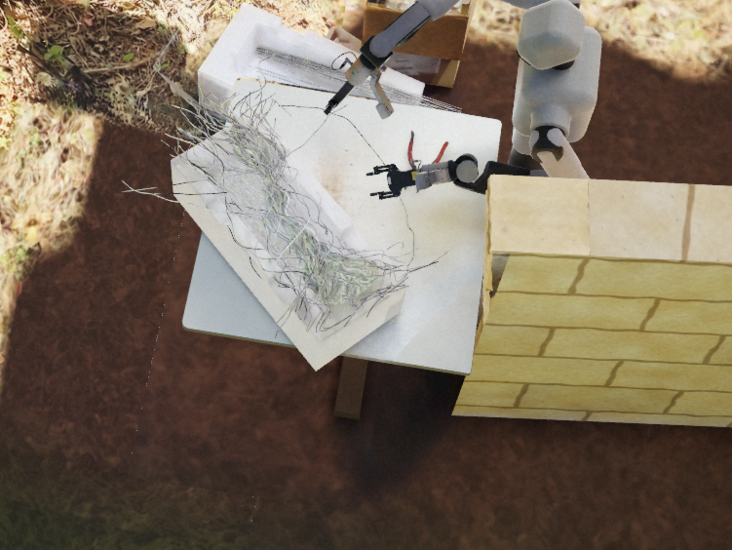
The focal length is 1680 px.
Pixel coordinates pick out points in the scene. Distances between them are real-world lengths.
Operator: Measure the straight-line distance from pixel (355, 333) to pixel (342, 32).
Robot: approx 1.62m
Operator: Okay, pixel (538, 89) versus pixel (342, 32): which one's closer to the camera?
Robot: Looks like pixel (538, 89).
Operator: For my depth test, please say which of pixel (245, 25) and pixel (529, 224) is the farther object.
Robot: Pixel (245, 25) is further away.
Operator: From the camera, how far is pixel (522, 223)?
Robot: Roughly 4.03m.
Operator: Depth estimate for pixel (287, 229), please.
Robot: Pixel (287, 229) sits about 4.42m away.
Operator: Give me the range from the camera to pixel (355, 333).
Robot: Approximately 4.41m.
